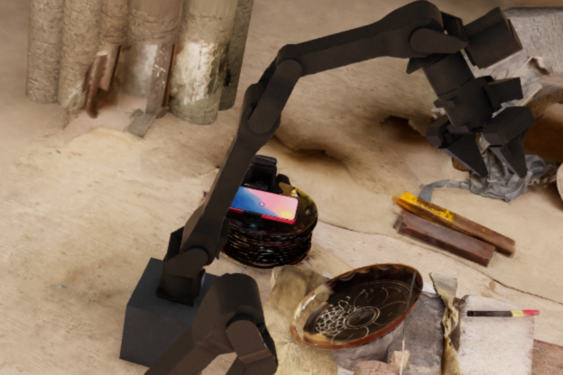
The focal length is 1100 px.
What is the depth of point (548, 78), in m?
2.445
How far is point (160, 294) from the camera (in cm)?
181.8
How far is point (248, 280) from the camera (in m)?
1.299
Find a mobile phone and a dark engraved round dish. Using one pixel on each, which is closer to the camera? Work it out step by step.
Mobile phone: at (268, 203), depth ≈ 210.9 cm
Dark engraved round dish: at (365, 291), depth ≈ 164.4 cm
Compare the depths: 164.4 < 210.9
Closer: dark engraved round dish
